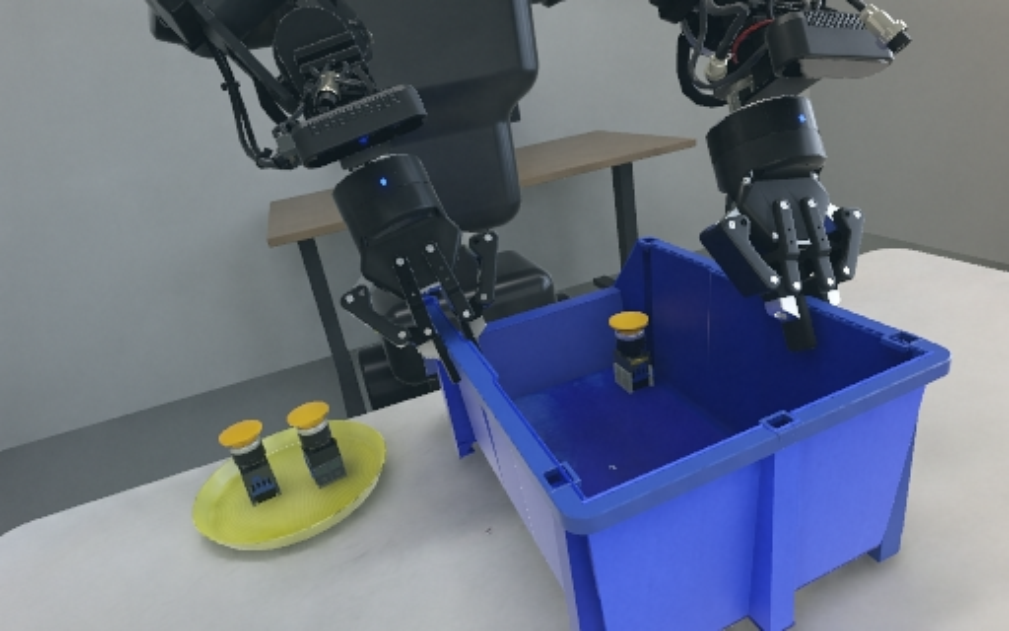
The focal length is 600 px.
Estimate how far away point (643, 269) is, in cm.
62.1
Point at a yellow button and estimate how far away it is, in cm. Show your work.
Pixel: (259, 476)
Endpoints: (236, 424), (272, 496)
Apparent span = √((272 − 236)² + (496 − 424)²) = 80 px
Real span ≈ 8.1 cm
Distance = focal length × real span ÷ apparent span = 600 × 8.1 ÷ 80 = 60.8 cm
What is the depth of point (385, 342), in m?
0.854
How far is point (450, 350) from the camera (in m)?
0.448
